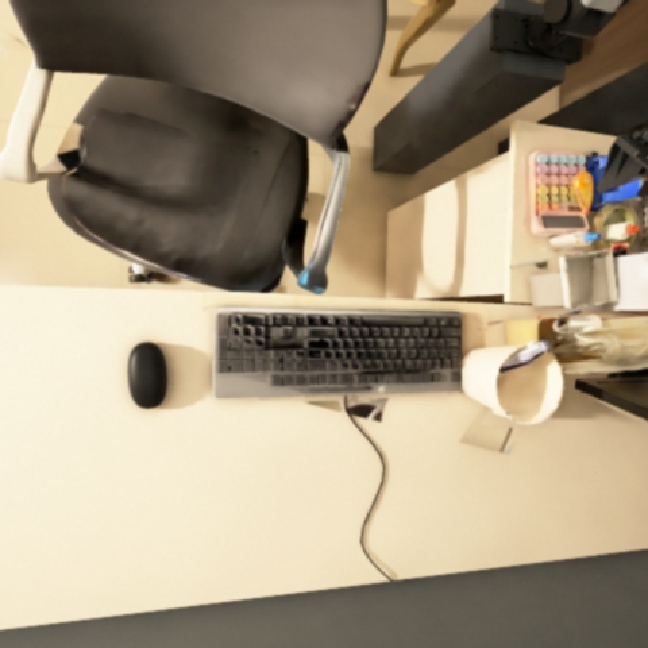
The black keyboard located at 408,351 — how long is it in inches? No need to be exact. 17 in.
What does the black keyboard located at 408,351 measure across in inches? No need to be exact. 6 in.
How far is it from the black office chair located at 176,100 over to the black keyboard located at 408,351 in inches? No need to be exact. 27 in.
